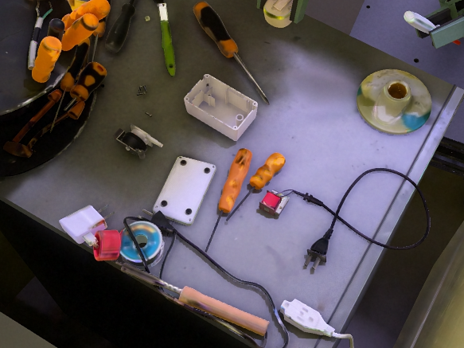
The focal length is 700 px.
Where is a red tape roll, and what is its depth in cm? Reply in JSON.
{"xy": [110, 242], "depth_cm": 87.8}
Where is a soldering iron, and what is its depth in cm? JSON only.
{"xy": [263, 324], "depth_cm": 86.2}
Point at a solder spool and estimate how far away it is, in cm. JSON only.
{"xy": [148, 232], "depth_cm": 90.0}
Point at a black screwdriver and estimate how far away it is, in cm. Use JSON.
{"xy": [116, 41], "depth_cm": 105.4}
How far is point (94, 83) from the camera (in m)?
1.010
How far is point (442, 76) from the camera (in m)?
1.642
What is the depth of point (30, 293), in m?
1.705
